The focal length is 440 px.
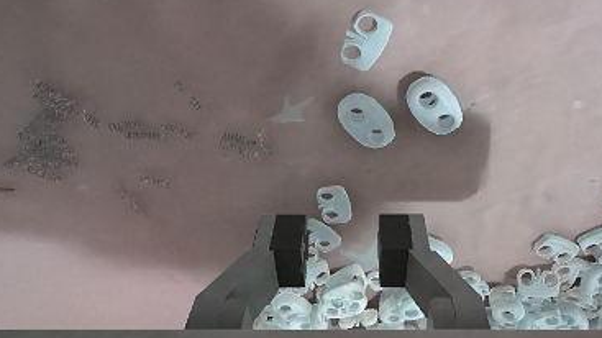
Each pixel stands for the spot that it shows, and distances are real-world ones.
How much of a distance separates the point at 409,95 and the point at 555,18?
0.049 m

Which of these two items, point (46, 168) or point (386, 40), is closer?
point (386, 40)

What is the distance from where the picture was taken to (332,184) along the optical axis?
0.545 feet

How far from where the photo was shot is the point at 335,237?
0.180 meters

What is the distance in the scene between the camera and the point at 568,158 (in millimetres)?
147

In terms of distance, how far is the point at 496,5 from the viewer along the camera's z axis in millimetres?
118

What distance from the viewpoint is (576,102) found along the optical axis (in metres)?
0.134

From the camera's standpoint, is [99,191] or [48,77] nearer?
[48,77]

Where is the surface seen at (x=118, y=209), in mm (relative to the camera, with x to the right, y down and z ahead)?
(-70, 15, 183)

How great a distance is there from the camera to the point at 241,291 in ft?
0.407

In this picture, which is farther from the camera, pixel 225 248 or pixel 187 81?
pixel 225 248

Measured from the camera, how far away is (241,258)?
0.424 feet

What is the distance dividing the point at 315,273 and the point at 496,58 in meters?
0.114

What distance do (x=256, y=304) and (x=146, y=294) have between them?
0.103m

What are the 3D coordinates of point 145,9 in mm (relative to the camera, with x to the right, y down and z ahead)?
(-45, -47, 132)

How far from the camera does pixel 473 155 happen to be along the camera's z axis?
0.495ft

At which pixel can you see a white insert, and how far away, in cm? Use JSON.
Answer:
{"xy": [333, 205], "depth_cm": 16.8}

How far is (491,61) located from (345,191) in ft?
0.230
